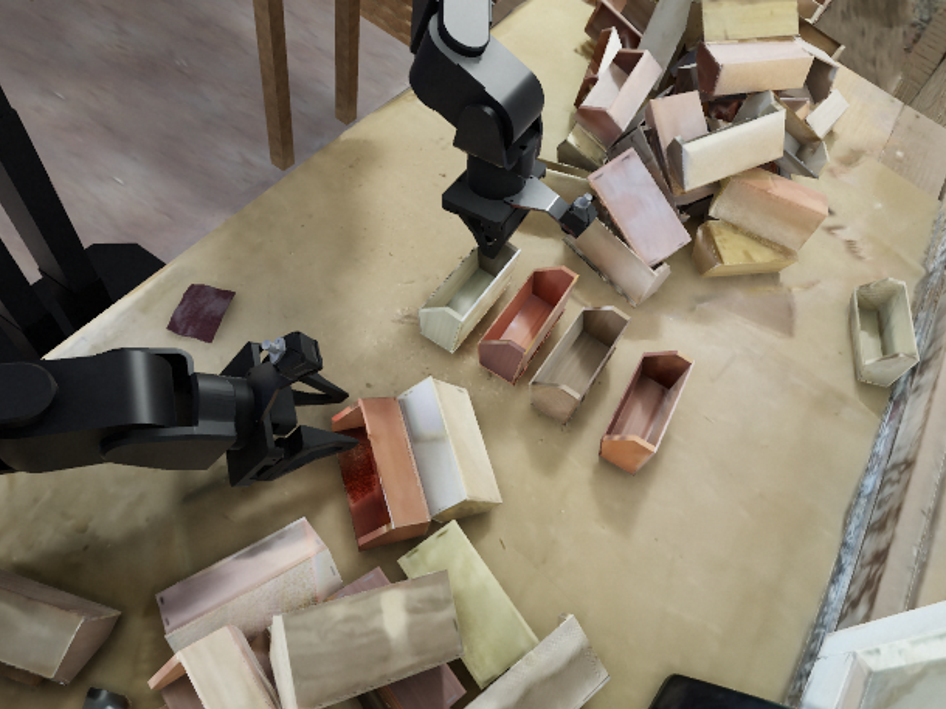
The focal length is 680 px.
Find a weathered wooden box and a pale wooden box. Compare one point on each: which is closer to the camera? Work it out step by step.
Weathered wooden box: pixel (321, 652), depth ≈ 44.5 cm
Pale wooden box: pixel (445, 432), depth ≈ 60.0 cm
Comparison: 44.5 < 60.0
Closer to the camera: weathered wooden box
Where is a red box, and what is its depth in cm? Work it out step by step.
Position in the image: (369, 498)
Edge pixels: (360, 399), (396, 541)
Size in the image = √((396 - 360)² + (541 - 399)²) = 146 px
Real size ≈ 12.9 cm
Depth = focal length × real size / size in the image = 680 × 12.9 / 146 = 60.1 cm
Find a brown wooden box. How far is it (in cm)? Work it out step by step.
Position in the image: (566, 379)
Edge pixels: (542, 412), (612, 305)
Size in the image = √((612 - 542)² + (412 - 305)²) = 128 px
Real size ≈ 13.5 cm
Depth = focal length × real size / size in the image = 680 × 13.5 / 128 = 71.7 cm
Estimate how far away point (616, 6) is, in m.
1.043
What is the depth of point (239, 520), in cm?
57.9
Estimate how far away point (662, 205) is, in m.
0.752
